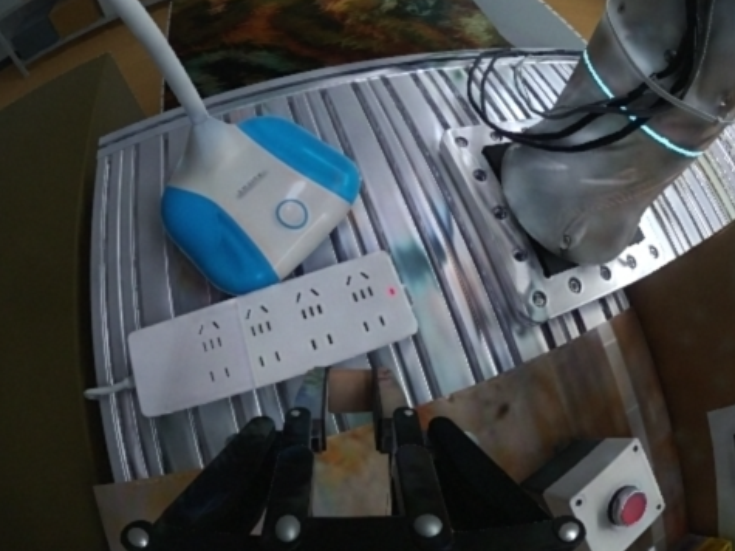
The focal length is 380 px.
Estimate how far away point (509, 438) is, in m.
0.273
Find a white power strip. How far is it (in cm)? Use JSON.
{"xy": [299, 310], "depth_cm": 28.8}
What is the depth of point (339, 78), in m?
0.428
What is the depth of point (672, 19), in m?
0.115
